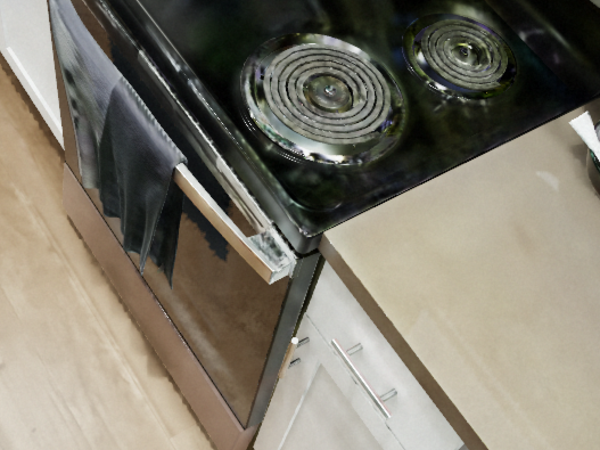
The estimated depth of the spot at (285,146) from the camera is 112.7 cm.
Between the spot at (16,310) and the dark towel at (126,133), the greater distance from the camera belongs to the spot at (16,310).
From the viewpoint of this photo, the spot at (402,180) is 112.8 cm away.
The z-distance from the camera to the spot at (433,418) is 103.4 cm.
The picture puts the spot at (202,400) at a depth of 173.9 cm.
